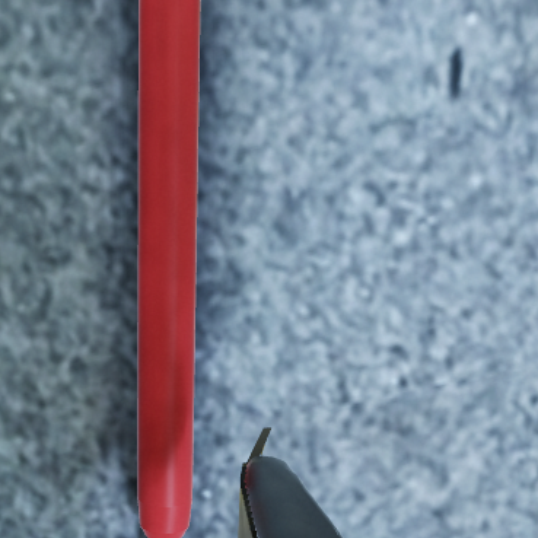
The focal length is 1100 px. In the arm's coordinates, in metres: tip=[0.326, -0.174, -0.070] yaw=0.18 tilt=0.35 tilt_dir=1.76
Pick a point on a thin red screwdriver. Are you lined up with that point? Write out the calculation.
Thin red screwdriver: pixel (166, 314)
Where the gripper would land: (114, 430)
Gap right in the picture ≈ 0.006 m
Gap up in the picture ≈ 0.016 m
Picture right, in the arm's axes = (cos(yaw), sin(yaw)) = (cos(0.18), sin(0.18)) = (0.984, 0.179)
Picture up, in the arm's axes = (-sin(yaw), cos(yaw)) = (-0.179, 0.984)
Move = gap right × picture right + gap up × picture up = 0.006 × (0.984, 0.179) + 0.016 × (-0.179, 0.984) = (0.003, 0.017) m
New position = tip + move = (0.326, -0.174) + (0.003, 0.017) = (0.329, -0.157) m
Length of the move = √(0.003² + 0.017²) = 0.017 m
Lined up (within 0.02 m)? 0.017 < 0.02, so yes
